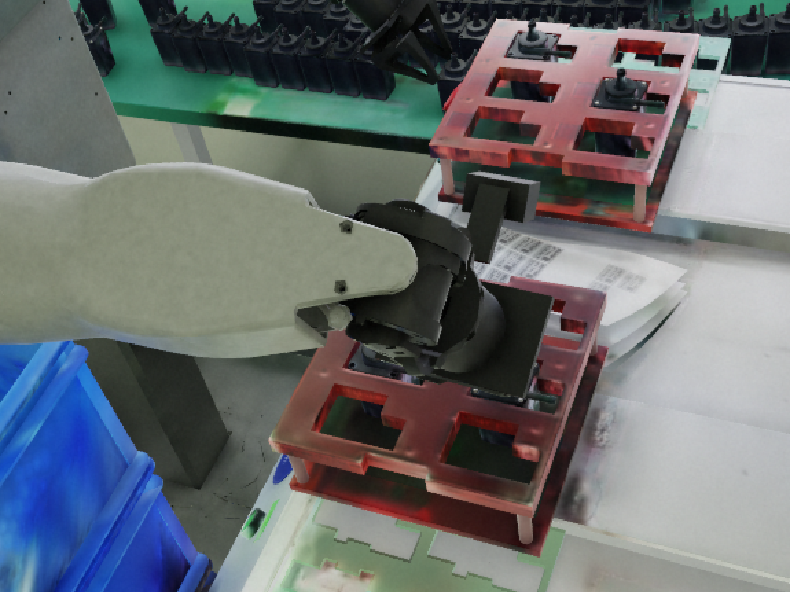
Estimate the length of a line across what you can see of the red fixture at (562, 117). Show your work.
Real size ~ 22.7 cm
Opposite edges: (452, 101), (684, 135)
Apparent size = sqrt((684 - 452)**2 + (135 - 101)**2) = 234 px
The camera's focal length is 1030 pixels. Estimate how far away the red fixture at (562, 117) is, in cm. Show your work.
Distance = focal length * real size / apparent size = 1030 * 22.7 / 234 = 99.9 cm
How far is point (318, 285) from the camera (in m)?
0.50
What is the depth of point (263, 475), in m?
1.70
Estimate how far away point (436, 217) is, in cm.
51.3
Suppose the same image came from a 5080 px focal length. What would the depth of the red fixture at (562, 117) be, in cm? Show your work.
Distance = focal length * real size / apparent size = 5080 * 22.7 / 234 = 492.8 cm
